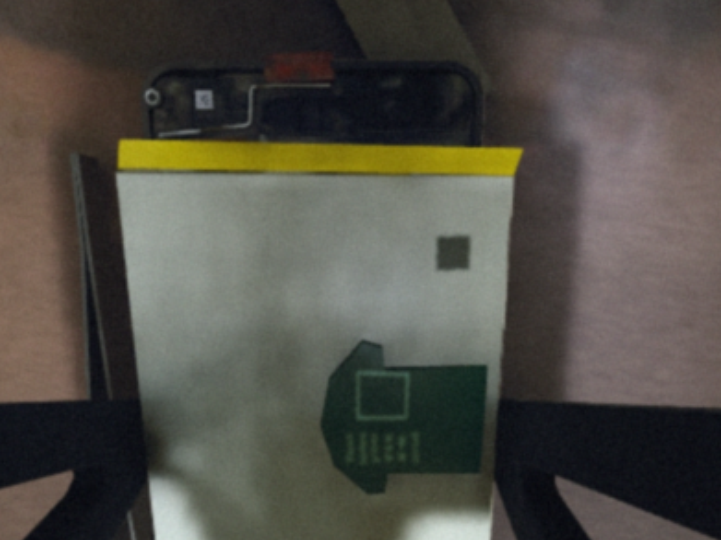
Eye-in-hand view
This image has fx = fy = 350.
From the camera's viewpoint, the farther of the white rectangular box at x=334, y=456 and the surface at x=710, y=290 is the surface at x=710, y=290.
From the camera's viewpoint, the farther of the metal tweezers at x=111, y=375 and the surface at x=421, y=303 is the metal tweezers at x=111, y=375.
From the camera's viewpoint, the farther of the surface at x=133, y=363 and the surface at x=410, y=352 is the surface at x=133, y=363.
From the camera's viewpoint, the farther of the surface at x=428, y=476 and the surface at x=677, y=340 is the surface at x=677, y=340.
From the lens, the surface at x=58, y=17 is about 3.4 inches away.
